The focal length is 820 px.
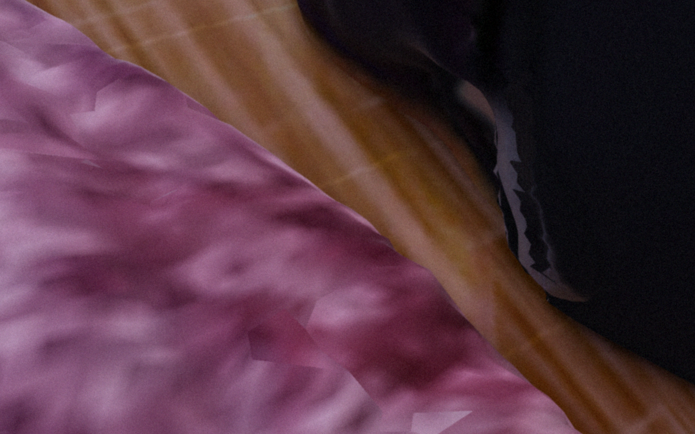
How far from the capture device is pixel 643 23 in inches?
5.75

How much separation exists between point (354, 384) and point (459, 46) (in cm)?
7.0

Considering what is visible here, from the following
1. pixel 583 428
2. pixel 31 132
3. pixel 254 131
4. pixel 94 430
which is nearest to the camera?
pixel 94 430

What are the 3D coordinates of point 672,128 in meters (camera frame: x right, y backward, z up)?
(0.060, -0.150, 0.016)

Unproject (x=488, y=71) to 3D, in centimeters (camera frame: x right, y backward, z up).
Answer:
(2.8, -16.2, 2.9)

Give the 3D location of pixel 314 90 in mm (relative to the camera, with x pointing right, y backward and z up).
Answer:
(-9, -217, 33)

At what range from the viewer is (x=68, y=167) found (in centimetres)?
13.8

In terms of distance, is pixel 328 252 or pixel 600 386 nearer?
pixel 328 252

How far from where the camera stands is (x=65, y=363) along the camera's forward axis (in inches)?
4.64

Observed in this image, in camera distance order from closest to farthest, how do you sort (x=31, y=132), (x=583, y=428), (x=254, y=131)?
(x=31, y=132) < (x=583, y=428) < (x=254, y=131)

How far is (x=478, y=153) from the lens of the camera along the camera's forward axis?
0.683 feet

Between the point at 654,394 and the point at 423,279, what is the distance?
77 mm

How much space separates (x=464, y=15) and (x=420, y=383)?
0.073 m

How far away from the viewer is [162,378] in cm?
12.4

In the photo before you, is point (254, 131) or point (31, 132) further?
point (254, 131)

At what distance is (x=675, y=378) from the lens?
19.0 cm

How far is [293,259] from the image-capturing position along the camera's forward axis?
146mm

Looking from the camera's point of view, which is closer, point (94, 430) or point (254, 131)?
point (94, 430)

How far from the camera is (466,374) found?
0.130 meters

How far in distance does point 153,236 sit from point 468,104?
94mm

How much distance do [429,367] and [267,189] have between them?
0.045 meters

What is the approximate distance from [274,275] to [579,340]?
85 mm

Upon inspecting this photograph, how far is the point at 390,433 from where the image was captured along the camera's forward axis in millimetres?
130
